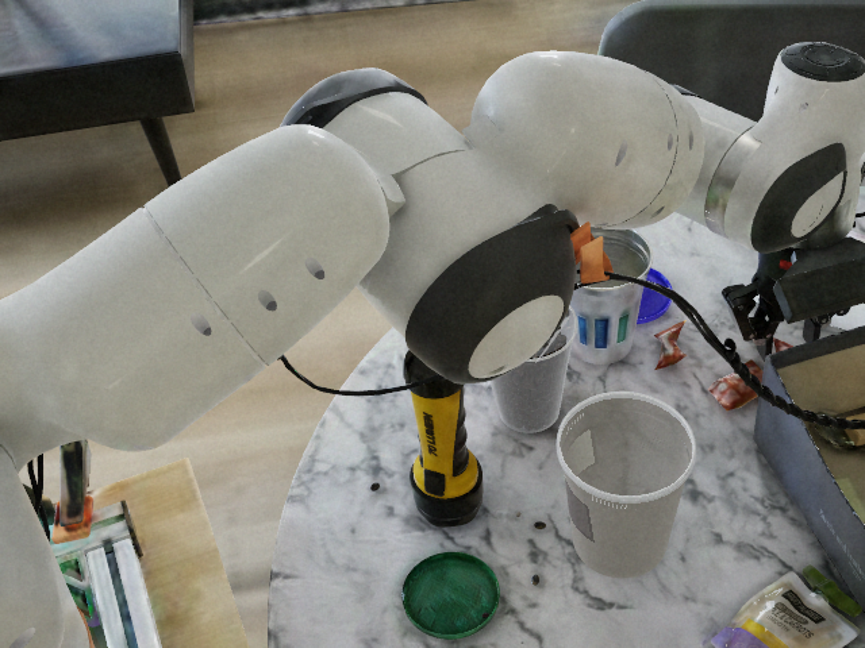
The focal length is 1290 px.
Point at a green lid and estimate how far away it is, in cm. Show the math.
Position in the image: (457, 605)
Endpoints: (401, 596), (499, 596)
Apparent size = 499 − 401 = 98 px
Physical size ≈ 8.7 cm
Distance = focal length × physical size ÷ apparent size = 1290 × 8.7 ÷ 98 = 114.5 cm
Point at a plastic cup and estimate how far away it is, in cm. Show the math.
Position in the image: (614, 523)
Endpoints: (626, 391), (626, 577)
Apparent size = 577 − 391 = 186 px
Physical size ≈ 16.5 cm
Distance = focal length × physical size ÷ apparent size = 1290 × 16.5 ÷ 186 = 114.4 cm
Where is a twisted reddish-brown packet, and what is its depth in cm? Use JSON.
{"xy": [669, 357], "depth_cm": 130.0}
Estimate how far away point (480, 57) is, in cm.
304.8
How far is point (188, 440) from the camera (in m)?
2.267
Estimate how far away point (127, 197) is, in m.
2.762
